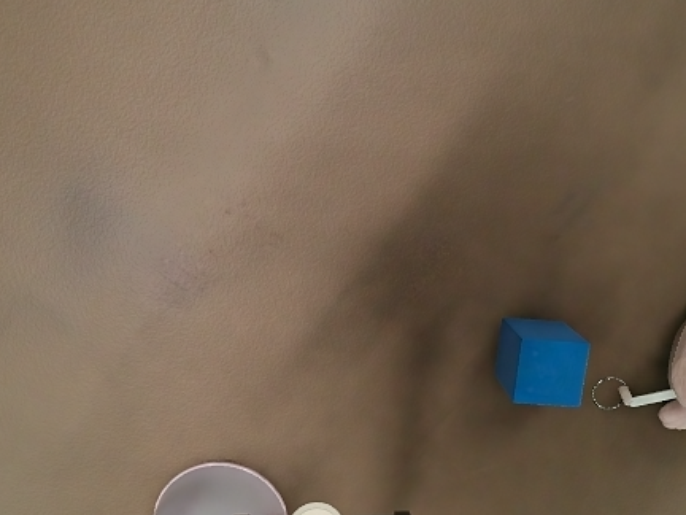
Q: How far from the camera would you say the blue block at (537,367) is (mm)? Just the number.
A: 299
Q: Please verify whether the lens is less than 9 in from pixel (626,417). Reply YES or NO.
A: NO
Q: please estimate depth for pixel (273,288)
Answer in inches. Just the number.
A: 12.7
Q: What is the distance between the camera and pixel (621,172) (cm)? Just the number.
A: 31.5
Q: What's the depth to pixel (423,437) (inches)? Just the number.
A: 13.6
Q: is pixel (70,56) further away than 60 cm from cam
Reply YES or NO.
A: NO
